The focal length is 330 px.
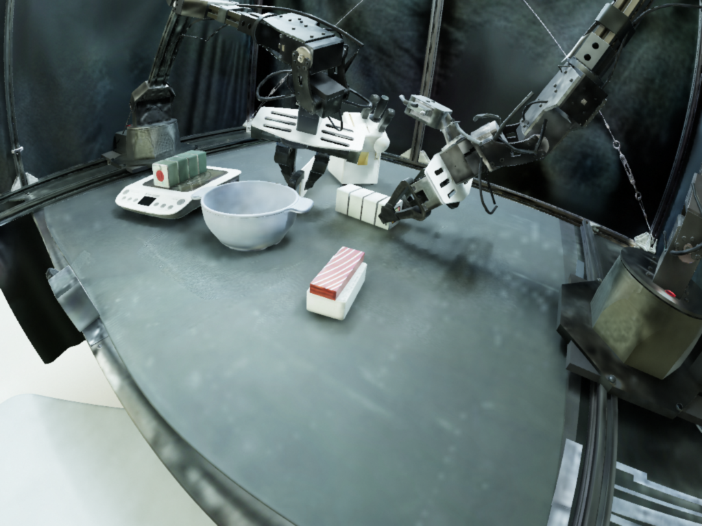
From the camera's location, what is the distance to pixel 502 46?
562 mm

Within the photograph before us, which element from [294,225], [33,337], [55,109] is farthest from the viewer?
[33,337]

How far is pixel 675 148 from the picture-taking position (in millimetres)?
426

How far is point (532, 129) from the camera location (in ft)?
0.977

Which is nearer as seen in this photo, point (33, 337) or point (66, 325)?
point (33, 337)

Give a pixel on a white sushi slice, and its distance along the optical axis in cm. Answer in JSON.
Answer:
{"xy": [373, 203], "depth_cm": 45.6}

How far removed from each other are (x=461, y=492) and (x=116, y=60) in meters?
1.083

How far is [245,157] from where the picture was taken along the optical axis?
29.10 inches

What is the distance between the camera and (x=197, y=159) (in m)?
0.486

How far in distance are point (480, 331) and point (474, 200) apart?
408mm

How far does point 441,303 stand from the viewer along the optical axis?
1.088 ft

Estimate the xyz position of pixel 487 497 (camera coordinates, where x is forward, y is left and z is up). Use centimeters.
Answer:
(16.0, -8.6, -14.7)

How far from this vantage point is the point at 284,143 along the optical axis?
0.402 metres

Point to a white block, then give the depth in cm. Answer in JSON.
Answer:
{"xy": [343, 301], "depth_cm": 28.4}

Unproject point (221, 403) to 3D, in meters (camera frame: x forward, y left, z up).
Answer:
(0.206, 0.090, -0.097)

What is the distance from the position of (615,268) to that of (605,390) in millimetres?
124

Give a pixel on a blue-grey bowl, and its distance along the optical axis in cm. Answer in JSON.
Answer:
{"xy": [245, 203], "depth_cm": 43.9}

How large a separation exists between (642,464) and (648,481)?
0.018m

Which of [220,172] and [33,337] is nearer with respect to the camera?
[220,172]

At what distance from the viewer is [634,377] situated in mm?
212
